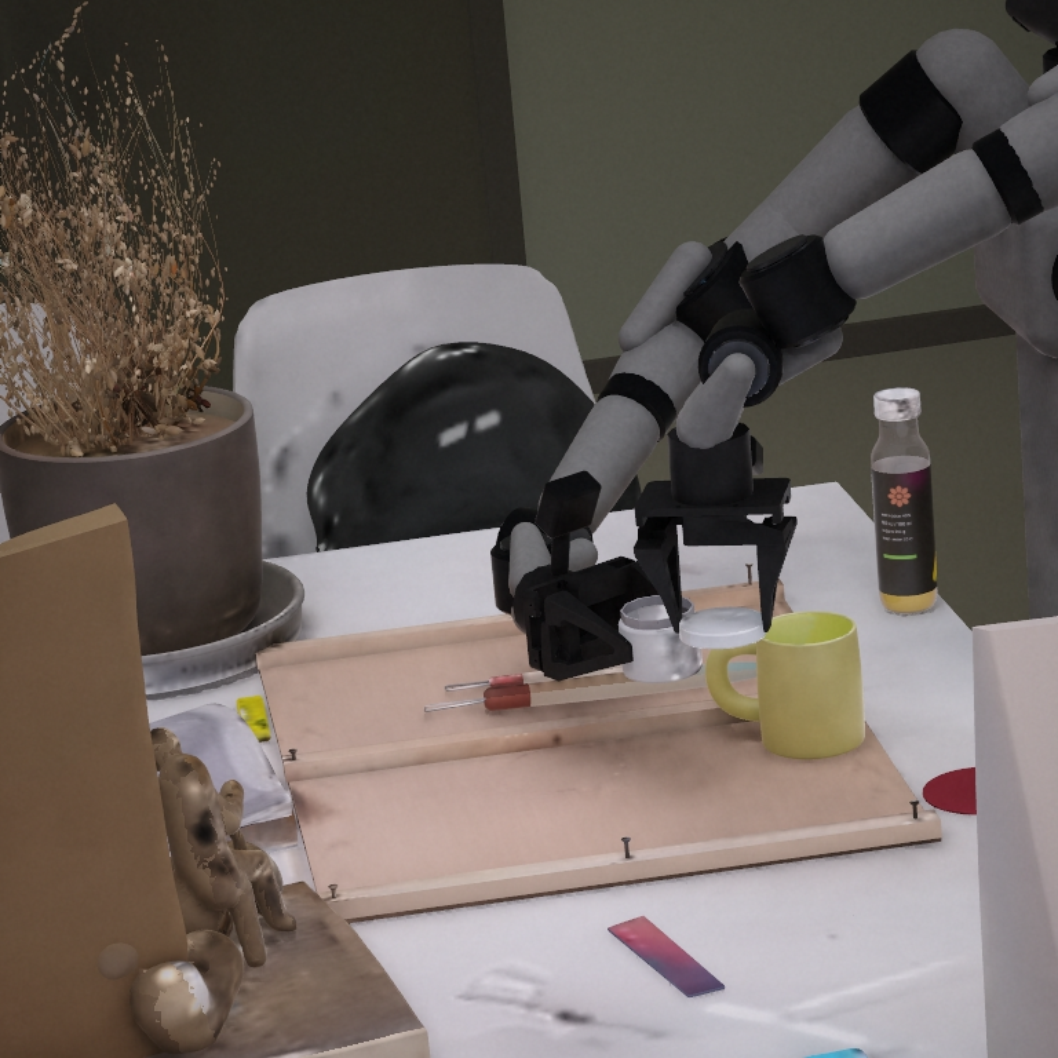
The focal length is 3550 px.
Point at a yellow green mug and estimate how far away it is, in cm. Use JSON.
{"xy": [824, 721], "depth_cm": 271.4}
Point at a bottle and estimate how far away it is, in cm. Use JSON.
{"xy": [897, 444], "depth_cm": 298.6}
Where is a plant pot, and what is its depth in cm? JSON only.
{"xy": [47, 453], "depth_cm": 306.0}
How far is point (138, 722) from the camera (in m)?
2.219
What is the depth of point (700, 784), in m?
2.698
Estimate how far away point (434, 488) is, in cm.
379.9
